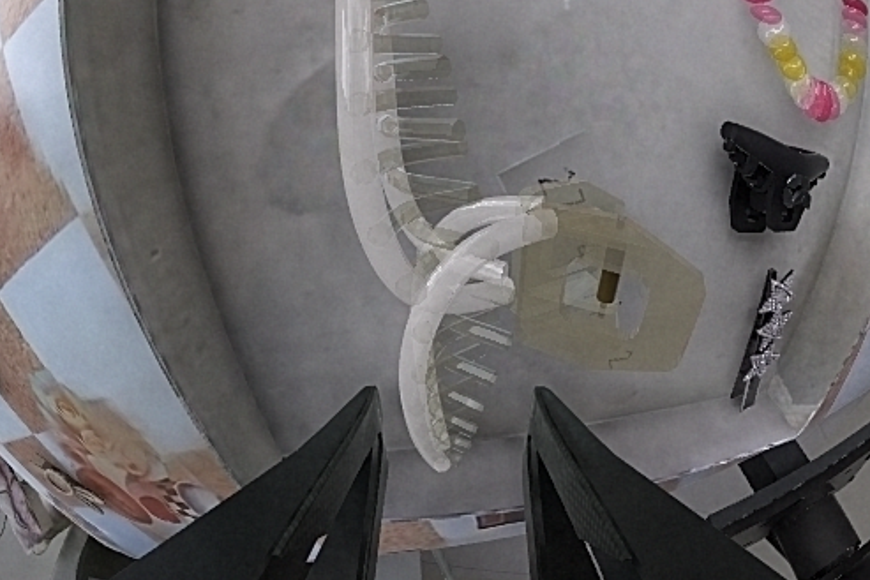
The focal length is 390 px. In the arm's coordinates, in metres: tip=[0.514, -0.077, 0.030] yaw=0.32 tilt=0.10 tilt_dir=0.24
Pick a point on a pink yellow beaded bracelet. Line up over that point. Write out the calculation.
Pink yellow beaded bracelet: at (805, 92)
Going straight down, the gripper lands at: (448, 377)
Offset right in the picture ≈ 0.092 m
Offset up in the picture ≈ 0.091 m
Picture right, in the arm's axes = (cos(yaw), sin(yaw)) = (cos(0.32), sin(0.32)) = (0.949, 0.315)
Picture up, in the arm's axes = (-sin(yaw), cos(yaw)) = (-0.315, 0.949)
Move = offset right × picture right + offset up × picture up = 0.092 × (0.949, 0.315) + 0.091 × (-0.315, 0.949) = (0.059, 0.115) m
New position = tip + move = (0.514, -0.077) + (0.059, 0.115) = (0.573, 0.038) m
Length of the move = √(0.059² + 0.115²) = 0.129 m
Lined up already (within 0.02 m)? 0.129 ≥ 0.02, so no
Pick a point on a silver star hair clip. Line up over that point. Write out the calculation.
Silver star hair clip: at (757, 351)
Going straight down, the gripper lands at: (448, 377)
Offset right in the picture ≈ 0.115 m
Offset up in the picture ≈ 0.002 m
Picture right, in the arm's axes = (cos(yaw), sin(yaw)) = (cos(0.32), sin(0.32)) = (0.949, 0.315)
Picture up, in the arm's axes = (-sin(yaw), cos(yaw)) = (-0.315, 0.949)
Move = offset right × picture right + offset up × picture up = 0.115 × (0.949, 0.315) + 0.002 × (-0.315, 0.949) = (0.109, 0.038) m
New position = tip + move = (0.514, -0.077) + (0.109, 0.038) = (0.623, -0.039) m
Length of the move = √(0.109² + 0.038²) = 0.115 m
Lined up already (within 0.02 m)? 0.115 ≥ 0.02, so no
